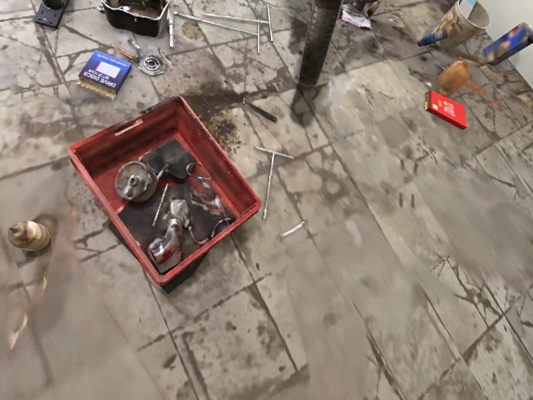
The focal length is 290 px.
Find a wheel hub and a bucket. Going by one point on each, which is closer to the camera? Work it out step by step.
Wheel hub: at (141, 185), depth ≈ 83.7 cm
Bucket: at (459, 24), depth ≈ 145.0 cm
Depths: 83.7 < 145.0
Closer to the camera: wheel hub
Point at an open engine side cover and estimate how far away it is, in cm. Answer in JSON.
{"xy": [134, 2], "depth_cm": 113.4}
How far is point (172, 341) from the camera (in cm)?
81.6
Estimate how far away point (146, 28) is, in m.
1.07
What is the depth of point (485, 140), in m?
1.44
